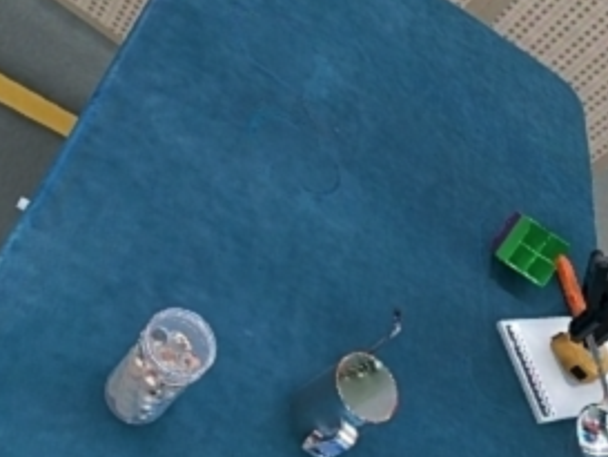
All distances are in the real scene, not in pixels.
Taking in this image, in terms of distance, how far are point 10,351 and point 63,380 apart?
4.6 centimetres

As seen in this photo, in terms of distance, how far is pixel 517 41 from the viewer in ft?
5.531

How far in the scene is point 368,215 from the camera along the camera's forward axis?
3.025ft

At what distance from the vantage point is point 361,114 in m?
1.018

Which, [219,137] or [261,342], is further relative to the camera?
[219,137]

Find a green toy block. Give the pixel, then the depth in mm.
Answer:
[542,255], 987 mm

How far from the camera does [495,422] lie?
2.785 feet

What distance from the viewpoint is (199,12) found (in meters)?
0.960

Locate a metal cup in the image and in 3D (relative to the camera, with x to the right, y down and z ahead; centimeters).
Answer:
(324, 431), at (1.8, 17.7, 69.0)

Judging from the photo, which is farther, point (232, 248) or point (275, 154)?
point (275, 154)

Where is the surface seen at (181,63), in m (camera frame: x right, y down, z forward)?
(-0.137, -0.185, 0.896)

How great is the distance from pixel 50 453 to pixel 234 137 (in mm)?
403

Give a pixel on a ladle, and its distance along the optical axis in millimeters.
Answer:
(591, 433), 746 millimeters

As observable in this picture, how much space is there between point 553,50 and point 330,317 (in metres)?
1.116

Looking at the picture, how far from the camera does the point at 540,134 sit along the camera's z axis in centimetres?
123.0

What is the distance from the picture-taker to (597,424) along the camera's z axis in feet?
2.438

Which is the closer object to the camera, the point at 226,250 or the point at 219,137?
the point at 226,250

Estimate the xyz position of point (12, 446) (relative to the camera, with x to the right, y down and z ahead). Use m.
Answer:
(-0.212, 0.159, 0.587)

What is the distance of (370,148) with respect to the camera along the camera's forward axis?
0.991 m

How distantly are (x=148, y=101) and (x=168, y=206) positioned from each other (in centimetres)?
13.0
